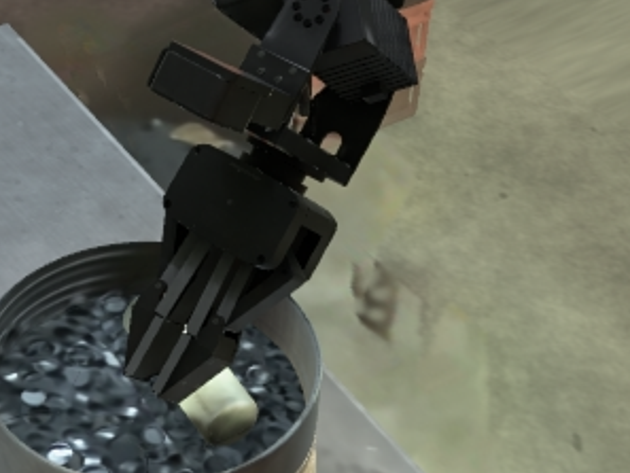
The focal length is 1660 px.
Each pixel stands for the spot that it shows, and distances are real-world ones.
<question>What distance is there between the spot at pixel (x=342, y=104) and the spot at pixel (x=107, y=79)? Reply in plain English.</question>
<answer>The vector from the spot at pixel (x=342, y=104) to the spot at pixel (x=107, y=79) has a length of 1380 mm.</answer>
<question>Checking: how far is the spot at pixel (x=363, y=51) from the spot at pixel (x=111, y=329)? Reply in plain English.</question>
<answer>Taking depth into account, the spot at pixel (x=363, y=51) and the spot at pixel (x=111, y=329) are 301 mm apart.</answer>
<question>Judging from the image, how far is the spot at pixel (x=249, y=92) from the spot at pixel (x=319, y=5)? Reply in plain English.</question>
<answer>The direct distance between the spot at pixel (x=249, y=92) and the spot at pixel (x=319, y=5) works out to 83 mm.</answer>
